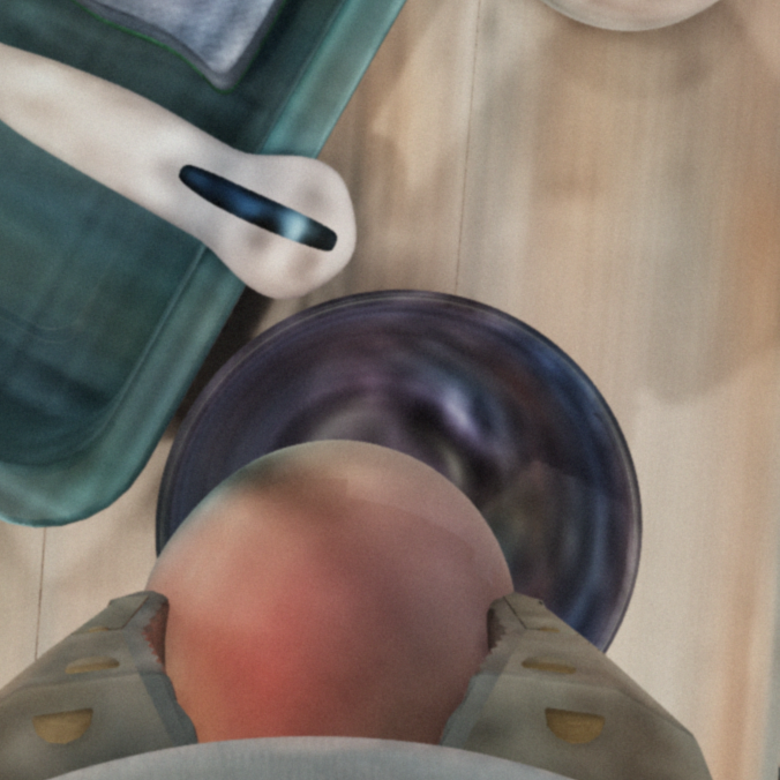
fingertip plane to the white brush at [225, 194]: 7.9 cm
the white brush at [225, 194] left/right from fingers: Left 2.9 cm
